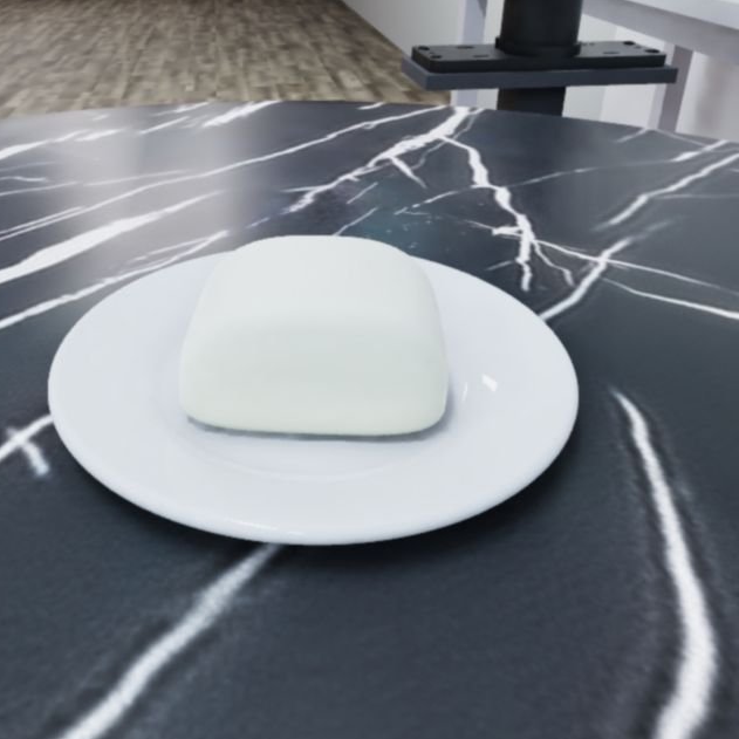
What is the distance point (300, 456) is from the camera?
211 mm

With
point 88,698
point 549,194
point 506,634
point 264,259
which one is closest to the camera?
point 88,698

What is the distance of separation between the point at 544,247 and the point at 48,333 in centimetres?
20.8

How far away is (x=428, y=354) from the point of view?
0.682ft

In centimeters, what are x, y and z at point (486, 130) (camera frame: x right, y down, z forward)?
(7.6, -15.6, 50.1)

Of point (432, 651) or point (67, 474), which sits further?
point (67, 474)

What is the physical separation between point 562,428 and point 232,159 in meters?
0.293

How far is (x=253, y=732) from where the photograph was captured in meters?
0.151

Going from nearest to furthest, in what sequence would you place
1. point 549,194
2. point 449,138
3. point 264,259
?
point 264,259
point 549,194
point 449,138

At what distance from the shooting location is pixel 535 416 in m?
0.216

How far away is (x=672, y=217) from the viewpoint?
38.0cm

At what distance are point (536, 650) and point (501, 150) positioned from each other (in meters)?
0.352

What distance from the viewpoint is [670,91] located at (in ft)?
5.986

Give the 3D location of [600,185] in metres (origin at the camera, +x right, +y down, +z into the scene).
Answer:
(0.121, -0.098, 0.415)

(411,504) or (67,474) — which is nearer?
(411,504)

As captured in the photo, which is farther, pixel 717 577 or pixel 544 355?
pixel 544 355

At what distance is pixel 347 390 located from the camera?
0.207m

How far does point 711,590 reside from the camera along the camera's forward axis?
0.615 ft

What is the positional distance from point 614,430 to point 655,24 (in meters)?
0.885

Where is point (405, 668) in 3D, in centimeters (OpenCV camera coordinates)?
(0.7, 5.9, 16.5)

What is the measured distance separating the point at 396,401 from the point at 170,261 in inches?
5.91

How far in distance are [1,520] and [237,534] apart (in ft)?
0.208

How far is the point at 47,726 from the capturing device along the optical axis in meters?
0.148
